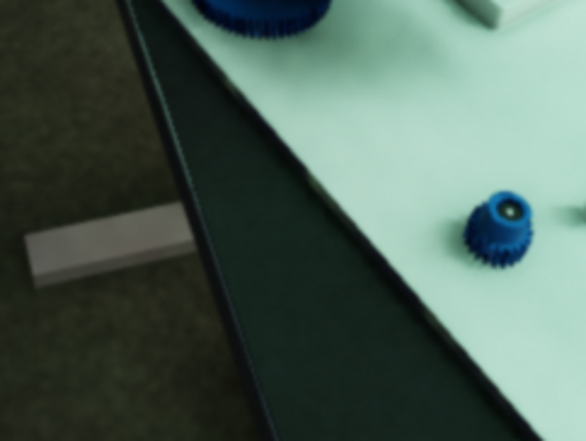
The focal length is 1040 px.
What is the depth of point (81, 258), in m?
1.321
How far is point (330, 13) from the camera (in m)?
0.438
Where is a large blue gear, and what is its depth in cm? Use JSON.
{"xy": [253, 3], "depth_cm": 42.2}
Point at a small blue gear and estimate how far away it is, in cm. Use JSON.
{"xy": [495, 245], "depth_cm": 35.4}
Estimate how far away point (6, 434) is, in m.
1.194
